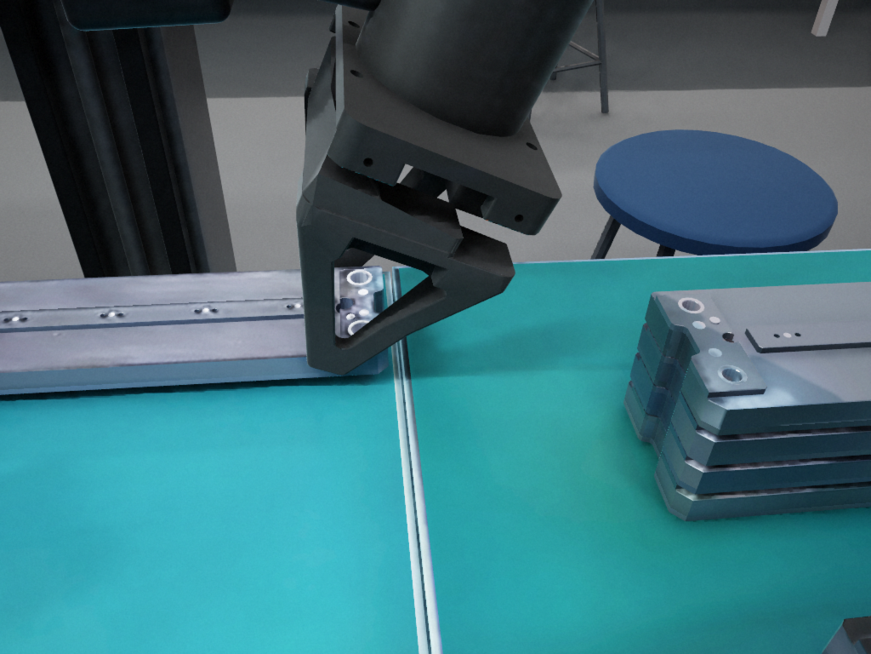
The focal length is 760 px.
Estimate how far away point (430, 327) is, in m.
0.306
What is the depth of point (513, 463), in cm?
25.2
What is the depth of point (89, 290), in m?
0.293
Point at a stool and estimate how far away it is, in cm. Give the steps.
Position in the image: (756, 198)
Edges: (596, 196), (829, 187)
Size in the image = √((829 - 596)² + (196 - 187)²) = 233 px
True size ≈ 31.6 cm
Distance from the camera = focal length × true size / size in the image = 760 × 31.6 / 233 = 103.1 cm
